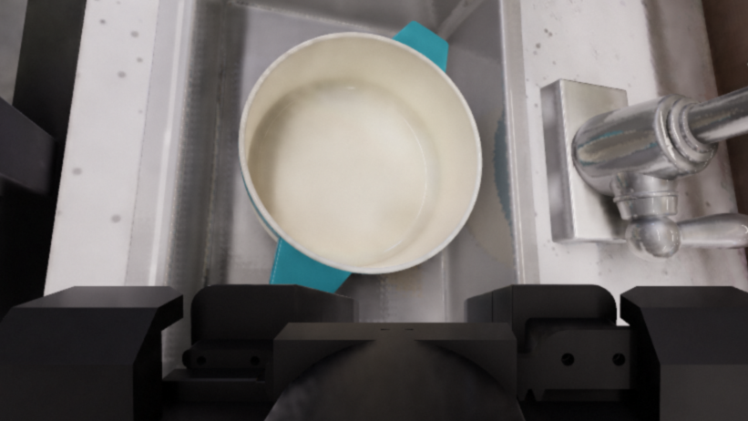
Lateral offset, tool tip to the spot at column 281, row 84? Round it.
=> Left by 7 cm
How far forward, along the gripper's axis, is the cream pot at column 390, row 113 from the tips of the jaws? Round it.
=> About 10 cm
Need to align with the tap lever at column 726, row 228: what's my horizontal and vertical correction? Round it.
=> Right by 15 cm, up by 3 cm
